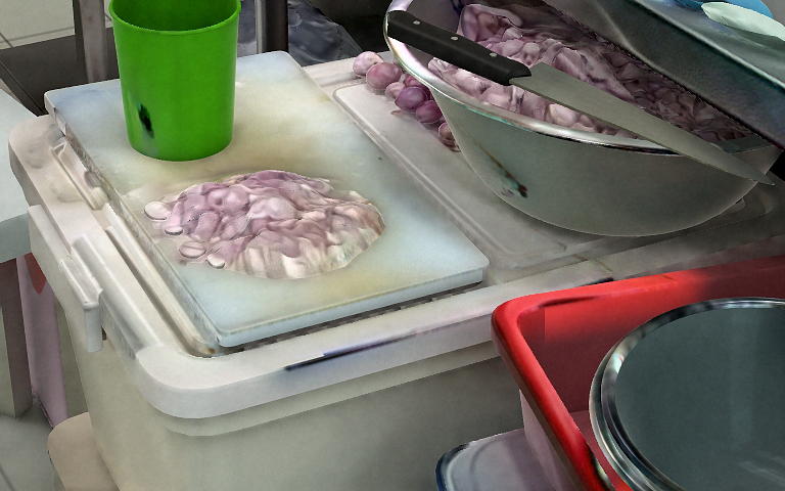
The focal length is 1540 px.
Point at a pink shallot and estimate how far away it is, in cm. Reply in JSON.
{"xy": [393, 74], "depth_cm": 131.4}
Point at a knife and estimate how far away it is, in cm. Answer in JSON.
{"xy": [504, 71], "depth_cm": 106.1}
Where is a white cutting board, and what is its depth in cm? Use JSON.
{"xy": [440, 261], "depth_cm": 108.1}
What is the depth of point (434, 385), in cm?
109.1
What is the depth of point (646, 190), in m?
1.06
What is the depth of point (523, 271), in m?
1.11
